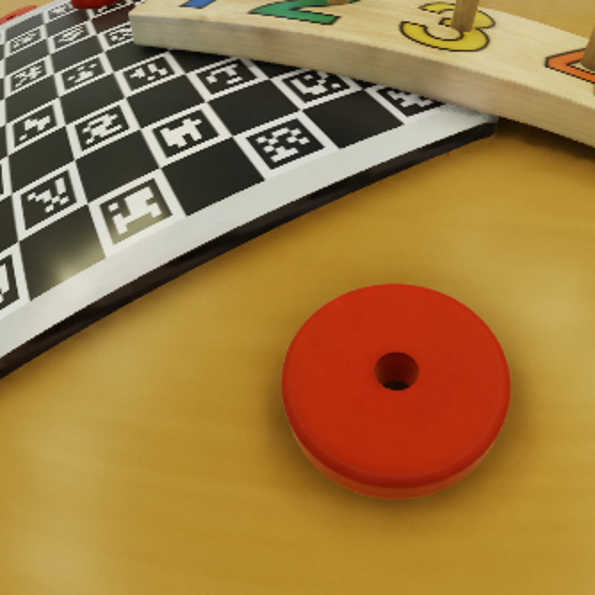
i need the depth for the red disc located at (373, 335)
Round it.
It's roughly 8 cm from the lens.

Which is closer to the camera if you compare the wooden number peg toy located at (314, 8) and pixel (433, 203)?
Pixel (433, 203), by the look of it.

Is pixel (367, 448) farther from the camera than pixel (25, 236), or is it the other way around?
pixel (25, 236)

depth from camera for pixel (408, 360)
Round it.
I'd say 8 cm.

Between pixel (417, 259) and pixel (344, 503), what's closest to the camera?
The nearer one is pixel (344, 503).

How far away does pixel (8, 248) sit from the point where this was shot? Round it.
Approximately 11 cm.

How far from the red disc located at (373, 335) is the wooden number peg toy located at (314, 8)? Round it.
Roughly 11 cm.

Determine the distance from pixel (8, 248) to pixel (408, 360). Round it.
Estimated: 10 cm.

